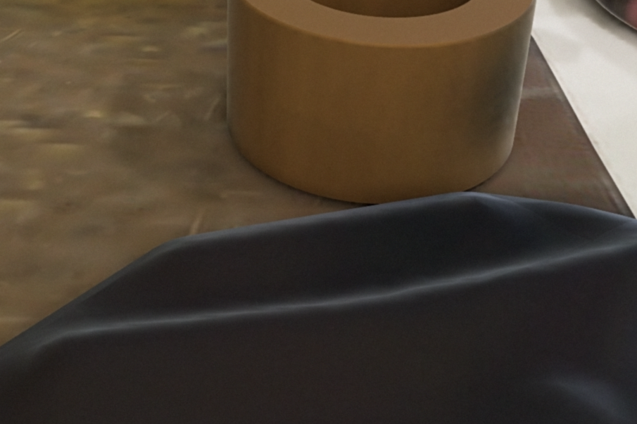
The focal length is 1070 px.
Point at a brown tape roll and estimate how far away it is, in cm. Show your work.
Location: (405, 46)
Endpoints: (227, 60), (526, 62)
Size in pixels = sqrt((526 - 227)^2 + (62 - 60)^2) = 299 px
Actual size ≈ 8.0 cm
Distance from the camera = focal length * actual size / size in pixels = 1070 * 8.0 / 299 = 28.6 cm
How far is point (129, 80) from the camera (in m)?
0.337
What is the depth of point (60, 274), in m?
0.256
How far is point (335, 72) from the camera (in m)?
0.266
